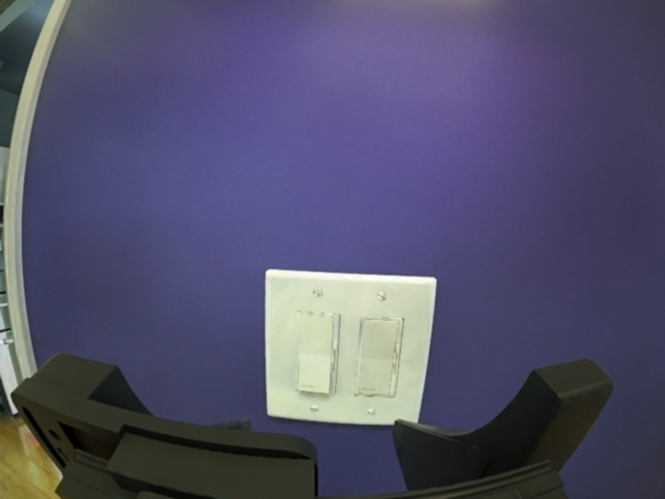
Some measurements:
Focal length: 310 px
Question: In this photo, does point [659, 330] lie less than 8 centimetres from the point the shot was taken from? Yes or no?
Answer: No.

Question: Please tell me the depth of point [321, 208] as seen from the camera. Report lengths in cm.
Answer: 23

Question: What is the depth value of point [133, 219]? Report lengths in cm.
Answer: 24

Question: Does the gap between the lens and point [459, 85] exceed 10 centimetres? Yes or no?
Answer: Yes.

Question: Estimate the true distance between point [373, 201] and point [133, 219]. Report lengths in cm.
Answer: 21

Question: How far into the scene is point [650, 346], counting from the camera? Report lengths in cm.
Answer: 20

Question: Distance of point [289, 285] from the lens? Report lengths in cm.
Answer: 23

